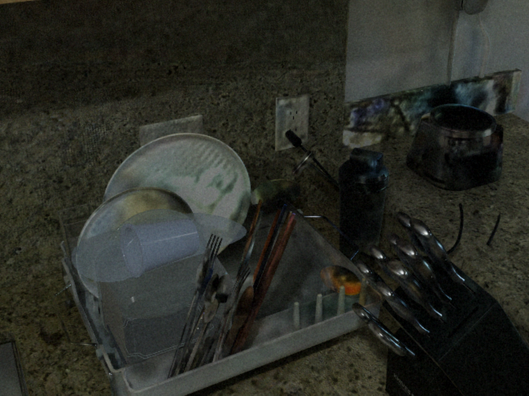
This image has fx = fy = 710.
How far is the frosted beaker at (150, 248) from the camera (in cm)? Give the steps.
True size ≈ 11.3 cm
Opposite edges: (121, 251), (199, 245)
Size in the image = √((199 − 121)² + (251 − 245)²) = 78 px
Depth = focal length × true size ÷ size in the image = 710 × 11.3 ÷ 78 = 102.9 cm
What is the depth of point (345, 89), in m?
1.46
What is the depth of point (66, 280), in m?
1.14
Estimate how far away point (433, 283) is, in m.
0.92
